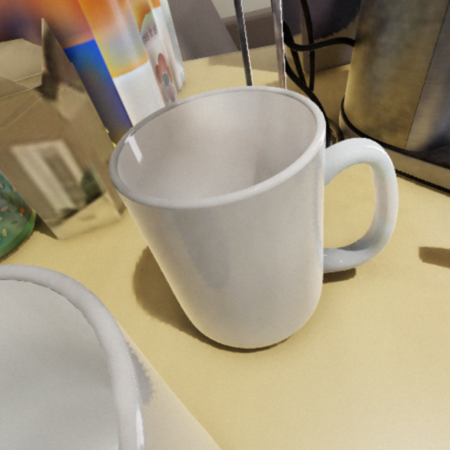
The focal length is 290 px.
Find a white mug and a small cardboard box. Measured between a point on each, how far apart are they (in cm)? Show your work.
White mug: at (212, 191), depth ≈ 18.5 cm
Small cardboard box: at (20, 127), depth ≈ 19.6 cm
Difference across the image ≈ 13.5 cm
Depth difference = 19.6 - 18.5 = 1.1 cm
Total distance = √(difference across the image² + depth difference²) = √(13.5² + 1.1²) = 13.5 cm
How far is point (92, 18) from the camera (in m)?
0.218
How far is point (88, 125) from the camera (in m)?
0.228
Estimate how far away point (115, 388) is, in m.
0.040
